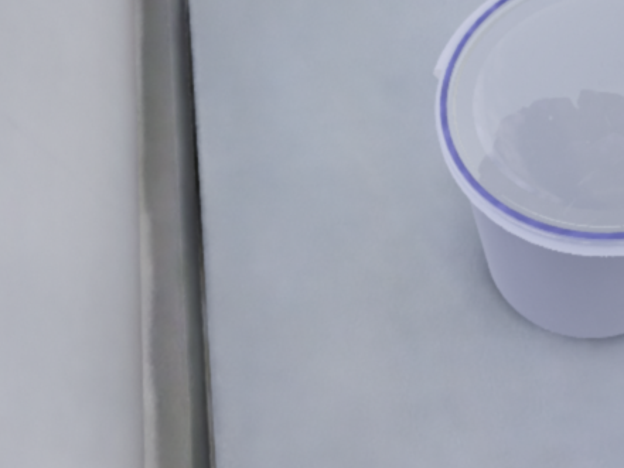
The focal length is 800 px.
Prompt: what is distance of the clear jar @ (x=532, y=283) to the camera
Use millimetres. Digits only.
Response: 310

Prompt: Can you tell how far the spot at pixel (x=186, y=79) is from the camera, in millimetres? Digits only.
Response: 476

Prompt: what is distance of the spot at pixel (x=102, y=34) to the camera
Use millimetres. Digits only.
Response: 423

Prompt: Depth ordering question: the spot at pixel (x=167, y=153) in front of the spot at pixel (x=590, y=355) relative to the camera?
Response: nope

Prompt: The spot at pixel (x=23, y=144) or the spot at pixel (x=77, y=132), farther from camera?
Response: spot at pixel (x=77, y=132)

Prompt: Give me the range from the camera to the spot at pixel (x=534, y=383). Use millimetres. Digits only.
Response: 366

